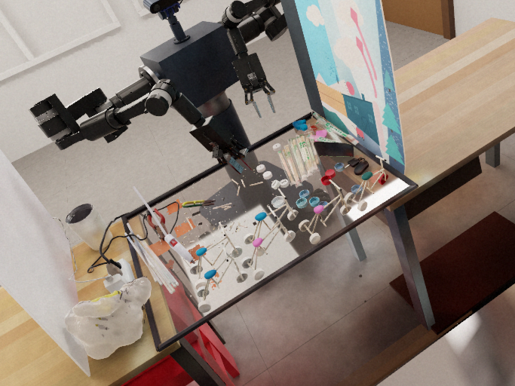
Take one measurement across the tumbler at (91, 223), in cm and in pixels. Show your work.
Real size ~ 8.9 cm
Opposite edges: (79, 236), (100, 215)
Size in pixels = sqrt((100 - 79)**2 + (236 - 215)**2) = 30 px
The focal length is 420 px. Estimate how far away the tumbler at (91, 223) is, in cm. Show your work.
Distance from the camera = focal length * real size / size in pixels = 420 * 8.9 / 30 = 124.6 cm
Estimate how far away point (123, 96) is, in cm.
150.4
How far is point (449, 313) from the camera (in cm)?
166.0
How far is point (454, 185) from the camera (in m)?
1.46
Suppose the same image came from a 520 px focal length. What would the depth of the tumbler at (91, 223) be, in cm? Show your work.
Distance from the camera = focal length * real size / size in pixels = 520 * 8.9 / 30 = 154.3 cm
